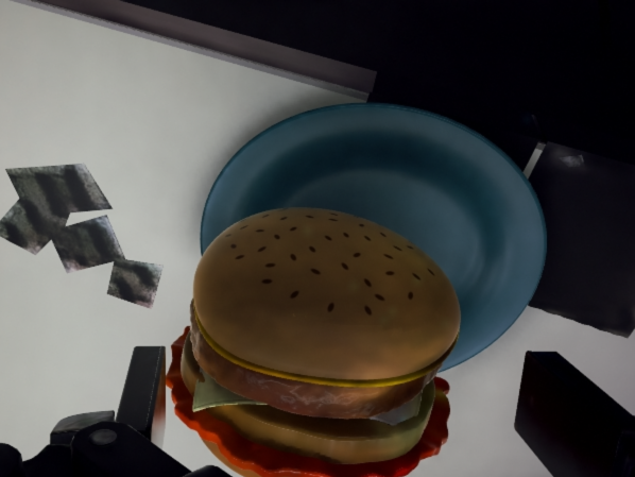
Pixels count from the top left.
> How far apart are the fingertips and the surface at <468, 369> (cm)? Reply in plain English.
Close to 8.0 cm.
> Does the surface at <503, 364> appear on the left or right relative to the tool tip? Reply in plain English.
Right, as far as I can tell.
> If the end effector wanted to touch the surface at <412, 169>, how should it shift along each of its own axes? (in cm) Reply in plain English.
Shift 2.7 cm to the right, 4.4 cm up and 3.4 cm forward.
